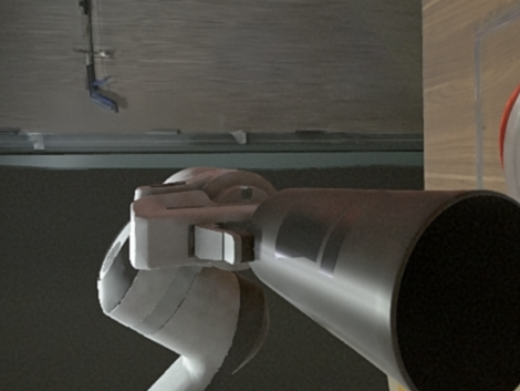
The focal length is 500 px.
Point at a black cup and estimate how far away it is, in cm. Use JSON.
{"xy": [467, 347], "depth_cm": 24.1}
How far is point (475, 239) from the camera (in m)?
0.252
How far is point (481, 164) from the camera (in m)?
0.826
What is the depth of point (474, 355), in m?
0.235
